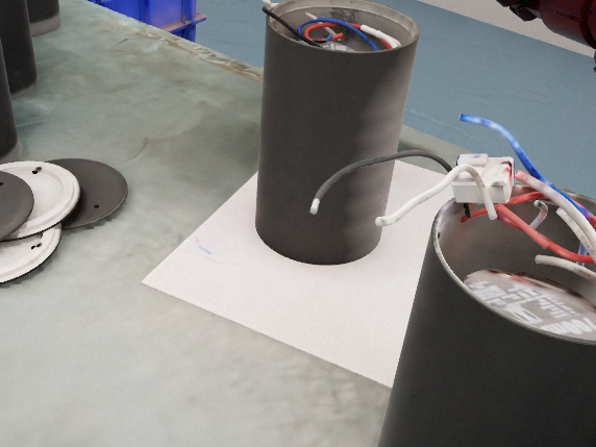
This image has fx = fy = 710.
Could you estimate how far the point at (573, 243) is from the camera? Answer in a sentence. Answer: I'd say 12.3 in.
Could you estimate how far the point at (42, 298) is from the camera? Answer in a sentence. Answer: I'd say 17.7 in.
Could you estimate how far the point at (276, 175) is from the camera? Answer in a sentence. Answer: I'd say 18.5 in.
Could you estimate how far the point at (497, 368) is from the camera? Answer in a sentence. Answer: I'd say 9.7 in.
